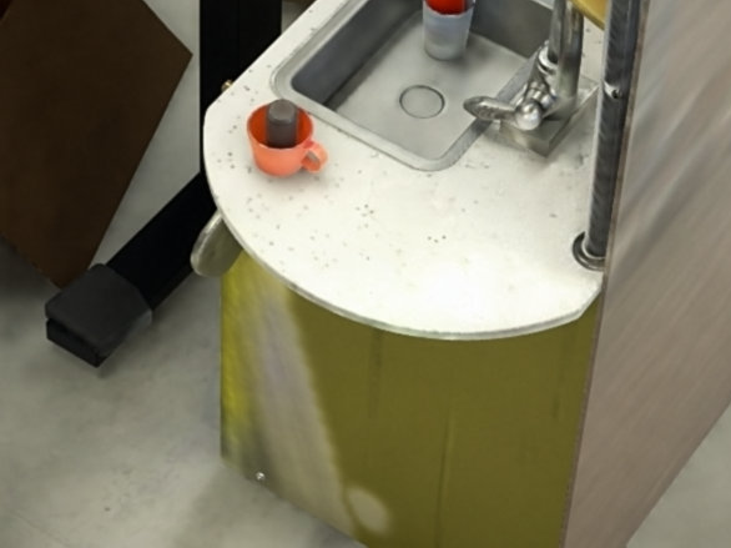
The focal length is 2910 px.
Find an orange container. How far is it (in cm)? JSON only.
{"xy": [291, 157], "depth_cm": 247.1}
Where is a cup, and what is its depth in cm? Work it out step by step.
Pixel: (449, 36)
Edge pixels: (423, 23), (470, 23)
Size in pixels = 470 - 423 = 47 px
Real size: about 4.3 cm
Distance from the camera = focal length * real size / size in pixels = 2910 * 4.3 / 47 = 266.2 cm
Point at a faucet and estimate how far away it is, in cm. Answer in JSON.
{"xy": [568, 43], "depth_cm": 238.6}
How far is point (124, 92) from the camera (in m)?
3.230
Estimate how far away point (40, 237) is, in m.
3.062
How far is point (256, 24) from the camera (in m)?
3.007
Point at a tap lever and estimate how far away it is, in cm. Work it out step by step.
Pixel: (523, 116)
Edge pixels: (464, 109), (552, 109)
Size in pixels = 552 - 464 = 88 px
Real size: about 7.9 cm
Distance from the camera = focal length * real size / size in pixels = 2910 * 7.9 / 88 = 261.2 cm
